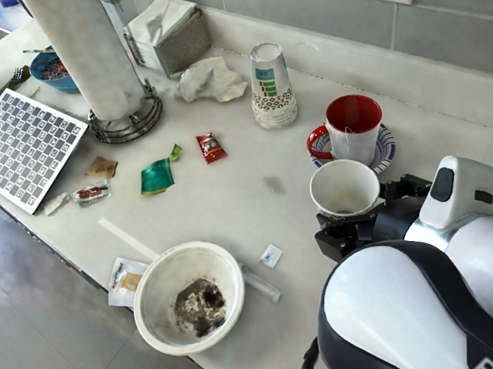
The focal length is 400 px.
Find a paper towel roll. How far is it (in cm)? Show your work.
Position in the image: (106, 91)
Opposite edges: (61, 61), (114, 27)
Apparent span = sqrt((114 - 61)^2 + (61 - 27)^2) = 63 px
Actual span ≈ 11.6 cm
Distance from the camera = focal length * actual span / apparent span = 400 * 11.6 / 63 = 73.7 cm
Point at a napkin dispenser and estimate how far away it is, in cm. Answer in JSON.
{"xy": [156, 45], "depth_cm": 90.2}
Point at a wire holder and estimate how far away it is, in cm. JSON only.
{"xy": [156, 99], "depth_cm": 90.9}
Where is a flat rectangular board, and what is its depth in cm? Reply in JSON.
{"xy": [25, 157], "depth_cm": 83.4}
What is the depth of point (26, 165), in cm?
82.3
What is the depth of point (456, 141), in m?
0.72
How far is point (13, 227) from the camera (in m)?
1.87
